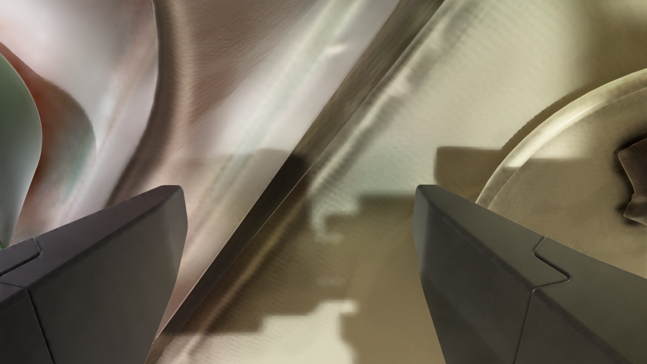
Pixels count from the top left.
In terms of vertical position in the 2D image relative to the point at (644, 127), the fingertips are further down.
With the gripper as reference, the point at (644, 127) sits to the right.
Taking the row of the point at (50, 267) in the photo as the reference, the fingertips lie above it.
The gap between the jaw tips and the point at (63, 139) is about 23.3 centimeters.
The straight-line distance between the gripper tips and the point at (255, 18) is 5.8 centimeters.
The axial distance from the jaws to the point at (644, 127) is 4.5 centimeters.
